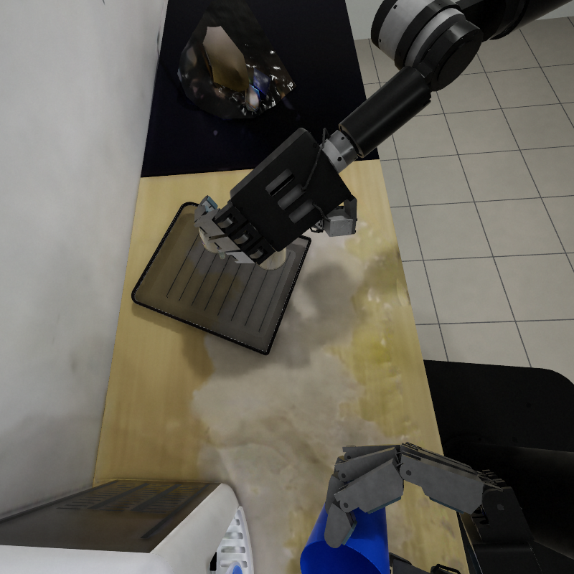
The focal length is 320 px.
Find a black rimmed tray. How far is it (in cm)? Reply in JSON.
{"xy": [230, 310], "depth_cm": 66.7}
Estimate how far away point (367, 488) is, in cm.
26.6
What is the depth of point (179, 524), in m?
0.329
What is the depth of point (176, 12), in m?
1.126
